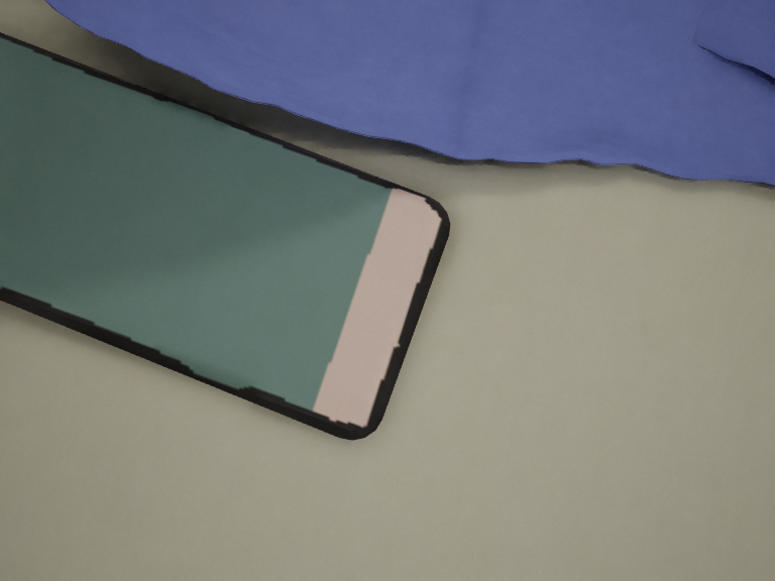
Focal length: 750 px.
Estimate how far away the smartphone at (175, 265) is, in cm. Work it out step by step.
Actual size: about 7.4 cm
Edge pixels: (141, 356), (231, 121)
Apparent size = sqrt((231 - 141)^2 + (356 - 121)^2) = 252 px
Depth = focal length * actual size / apparent size = 750 * 7.4 / 252 = 22.0 cm
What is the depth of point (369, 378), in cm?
20.9
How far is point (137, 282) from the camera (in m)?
0.213
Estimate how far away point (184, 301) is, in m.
0.213
